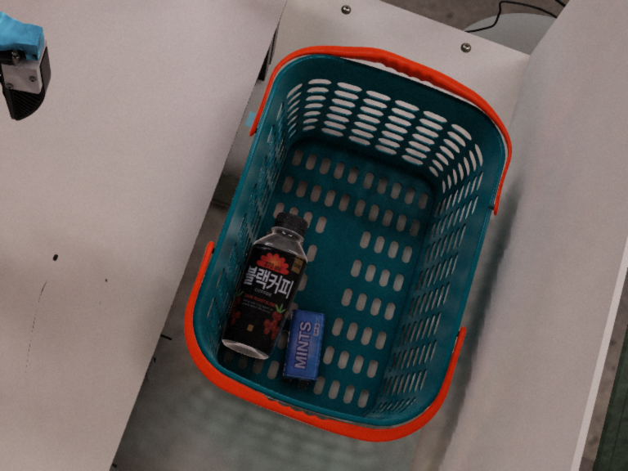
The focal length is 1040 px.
Assess if the coffee bottle at <255, 310> is at a larger distance from the camera than pixel <496, 72>.
A. Yes
B. No
B.
Assess if pixel <431, 253> is at a larger distance from the camera than pixel <118, 239>.
A. Yes
B. No
A.
Estimate how far pixel <118, 239> lies from the teal basket at <315, 298> in the physical scene.
A. 26.5 cm
B. 16.5 cm
C. 10.3 cm
D. 42.5 cm
A.
What's the depth of the teal basket at <315, 298> in this frame?
A. 238.9 cm
B. 123.0 cm
C. 464.1 cm
D. 901.5 cm
B.
